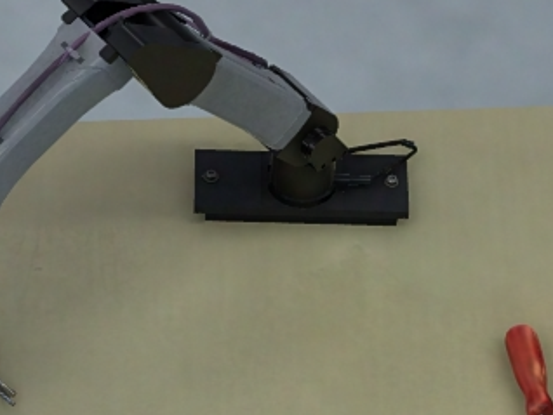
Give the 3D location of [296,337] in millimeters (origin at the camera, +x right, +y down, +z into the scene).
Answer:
(19, 123, 2840)

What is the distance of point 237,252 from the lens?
2904 mm

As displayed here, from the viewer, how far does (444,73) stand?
13.495 feet

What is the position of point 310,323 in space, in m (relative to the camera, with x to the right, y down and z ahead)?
(0.032, 0.110, 2.852)

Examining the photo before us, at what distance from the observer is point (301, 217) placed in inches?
115.16

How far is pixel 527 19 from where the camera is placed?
4188mm

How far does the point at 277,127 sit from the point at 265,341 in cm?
20.8

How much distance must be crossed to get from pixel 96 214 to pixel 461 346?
0.380m

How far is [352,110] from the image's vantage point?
4.061 metres

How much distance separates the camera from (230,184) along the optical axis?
9.599ft

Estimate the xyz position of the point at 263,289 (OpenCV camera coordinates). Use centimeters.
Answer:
(-1.2, 7.8, 287.6)

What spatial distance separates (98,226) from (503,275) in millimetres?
394

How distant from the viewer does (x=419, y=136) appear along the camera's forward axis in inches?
118.64

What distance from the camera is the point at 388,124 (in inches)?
118.98

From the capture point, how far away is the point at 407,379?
281.5 centimetres
